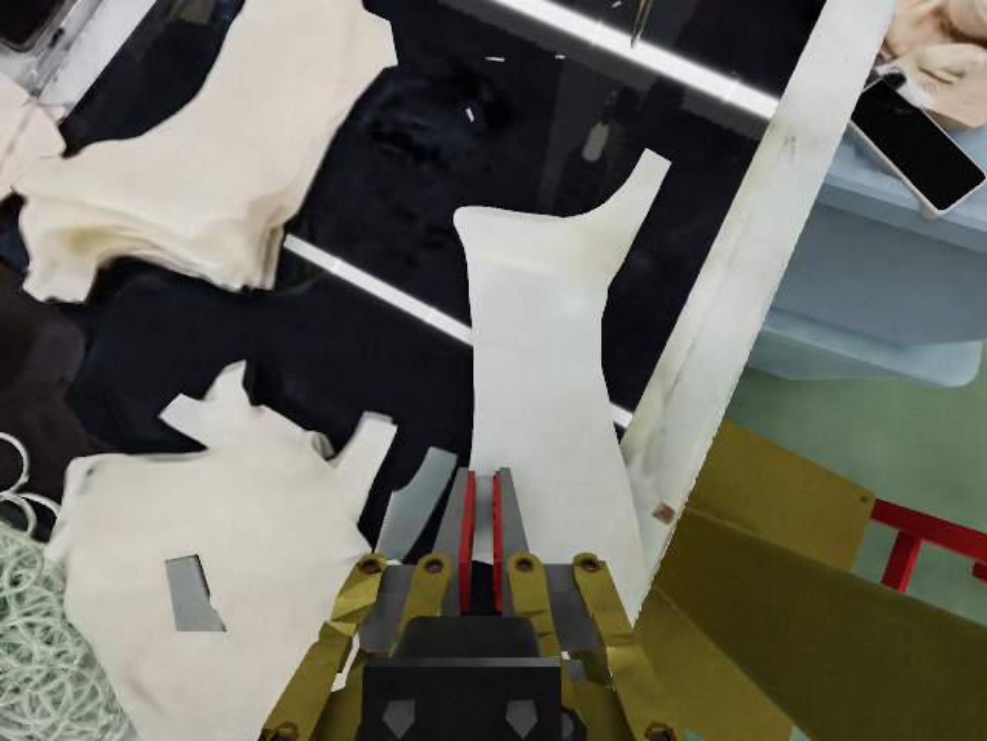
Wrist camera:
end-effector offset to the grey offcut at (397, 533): 1.9 in left, 1.6 in down, 0.9 in forward
